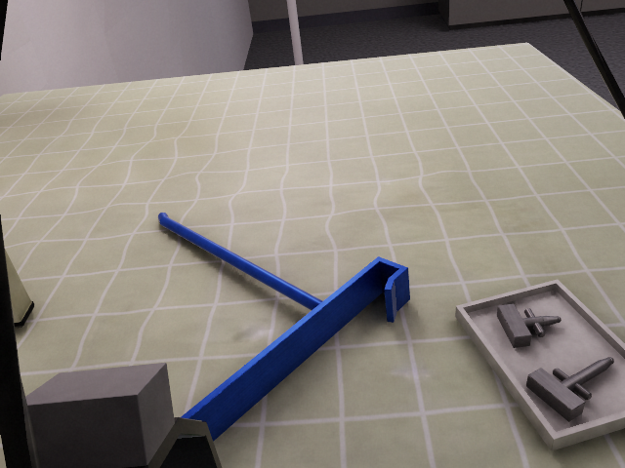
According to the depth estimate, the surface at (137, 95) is 0.727m from the camera.
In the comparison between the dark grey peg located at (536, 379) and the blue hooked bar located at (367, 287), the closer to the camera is the dark grey peg.
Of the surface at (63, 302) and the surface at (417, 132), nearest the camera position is the surface at (63, 302).
